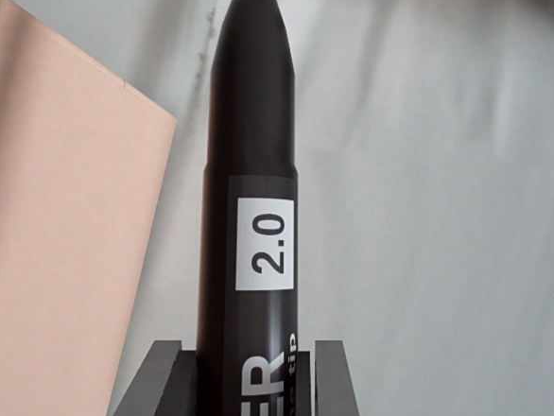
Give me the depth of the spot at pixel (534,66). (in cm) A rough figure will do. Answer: roughly 21cm
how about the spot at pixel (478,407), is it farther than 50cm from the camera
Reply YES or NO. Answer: NO
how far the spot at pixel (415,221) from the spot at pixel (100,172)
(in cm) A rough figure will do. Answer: roughly 12cm
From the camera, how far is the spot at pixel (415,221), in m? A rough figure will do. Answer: roughly 0.21m
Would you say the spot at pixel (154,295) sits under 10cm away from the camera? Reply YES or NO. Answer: NO
